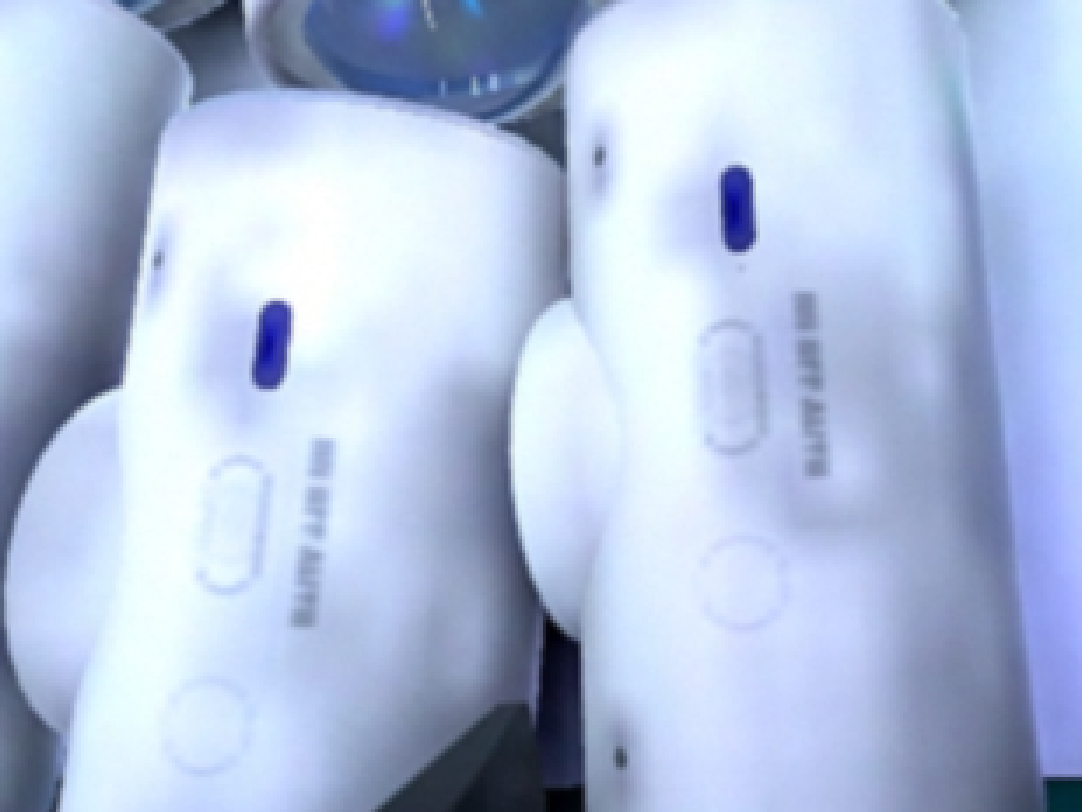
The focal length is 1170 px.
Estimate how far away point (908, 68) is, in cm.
12.0
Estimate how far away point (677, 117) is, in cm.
11.7
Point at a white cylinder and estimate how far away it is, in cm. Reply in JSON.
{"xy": [768, 694], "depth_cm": 10.4}
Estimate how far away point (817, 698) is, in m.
0.103
